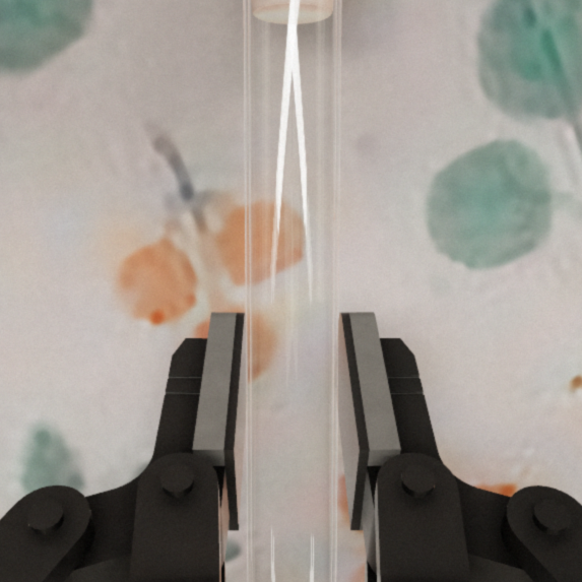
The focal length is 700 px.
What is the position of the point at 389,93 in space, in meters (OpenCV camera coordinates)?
(0.023, -0.047, 0.168)

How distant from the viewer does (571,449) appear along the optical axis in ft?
0.601

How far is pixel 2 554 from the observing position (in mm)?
95

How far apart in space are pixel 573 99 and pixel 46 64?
4.94 inches

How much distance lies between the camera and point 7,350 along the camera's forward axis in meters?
0.173

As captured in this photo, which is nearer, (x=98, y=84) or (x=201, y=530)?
(x=201, y=530)

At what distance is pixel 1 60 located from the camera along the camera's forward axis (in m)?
0.163

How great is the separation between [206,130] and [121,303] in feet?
0.154

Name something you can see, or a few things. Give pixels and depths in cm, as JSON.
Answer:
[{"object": "glass tube", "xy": [295, 242], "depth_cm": 13.5}]

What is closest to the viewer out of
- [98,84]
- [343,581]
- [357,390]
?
[357,390]

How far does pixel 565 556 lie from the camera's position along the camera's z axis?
0.316ft

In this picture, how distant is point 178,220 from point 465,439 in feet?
0.301

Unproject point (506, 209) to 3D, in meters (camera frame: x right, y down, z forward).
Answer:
(0.053, -0.020, 0.173)

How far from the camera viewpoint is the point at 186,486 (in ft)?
0.337

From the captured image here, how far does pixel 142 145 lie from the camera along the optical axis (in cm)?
16.7

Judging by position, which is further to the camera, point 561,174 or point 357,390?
point 561,174

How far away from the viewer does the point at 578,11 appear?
167mm
